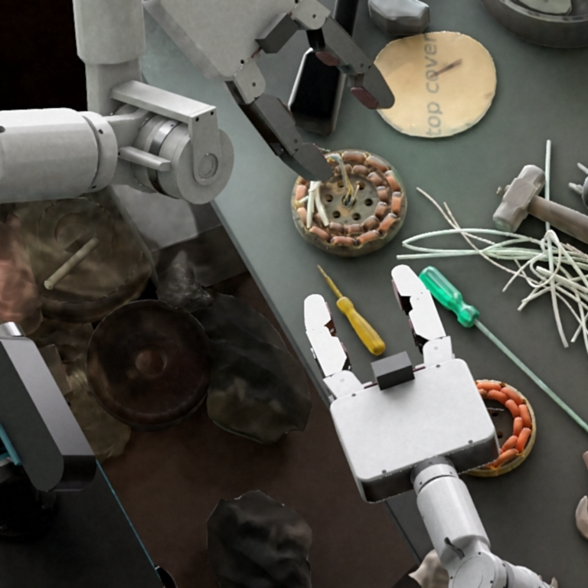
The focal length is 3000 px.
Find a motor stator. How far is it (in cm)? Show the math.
Position in the image: (310, 219)
Edge pixels: (290, 203), (406, 203)
Apparent size = 406 - 290 = 116 px
Actual size ≈ 13.4 cm
Distance = focal length × actual size / apparent size = 3000 × 13.4 / 116 = 346.6 cm
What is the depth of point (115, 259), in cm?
422.2
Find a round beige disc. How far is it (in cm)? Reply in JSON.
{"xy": [453, 83], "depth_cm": 354.2}
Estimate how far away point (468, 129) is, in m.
3.52
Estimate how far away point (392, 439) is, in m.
3.16
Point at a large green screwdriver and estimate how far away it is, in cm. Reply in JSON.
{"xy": [432, 282], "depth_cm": 341.0}
